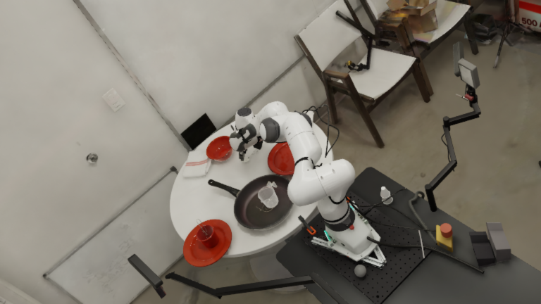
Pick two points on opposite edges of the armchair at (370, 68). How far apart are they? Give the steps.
Actual size ≈ 60.3 cm
Edge pixels: (324, 89), (412, 51)
Size in pixels = √((412 - 324)² + (89 - 51)²) = 96 px
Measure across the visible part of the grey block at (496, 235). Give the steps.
Actual size ≈ 14.0 cm
Edge pixels: (492, 222), (505, 260)
Size in pixels = √((505 - 492)² + (260 - 222)²) = 40 px
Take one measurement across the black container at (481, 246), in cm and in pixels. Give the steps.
Actual size ≈ 12.7 cm
Edge pixels: (477, 231), (487, 266)
Size in pixels = √((487 - 477)² + (266 - 231)²) = 36 px
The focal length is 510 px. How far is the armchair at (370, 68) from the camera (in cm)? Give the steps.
Depth = focal length × actual size / size in pixels = 510 × 60.3 / 96 = 320.3 cm
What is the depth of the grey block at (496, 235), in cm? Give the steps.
Depth = focal length × actual size / size in pixels = 510 × 14.0 / 40 = 178.5 cm
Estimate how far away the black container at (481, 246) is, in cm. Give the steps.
Depth = focal length × actual size / size in pixels = 510 × 12.7 / 36 = 179.9 cm
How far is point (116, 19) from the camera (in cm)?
259.3
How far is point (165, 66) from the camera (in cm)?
287.1
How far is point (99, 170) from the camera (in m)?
2.915
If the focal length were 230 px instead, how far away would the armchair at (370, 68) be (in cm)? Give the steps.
Depth = focal length × actual size / size in pixels = 230 × 60.3 / 96 = 144.5 cm
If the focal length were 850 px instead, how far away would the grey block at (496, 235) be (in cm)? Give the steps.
Depth = focal length × actual size / size in pixels = 850 × 14.0 / 40 = 297.5 cm
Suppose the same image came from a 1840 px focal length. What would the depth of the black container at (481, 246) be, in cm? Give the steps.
Depth = focal length × actual size / size in pixels = 1840 × 12.7 / 36 = 649.1 cm
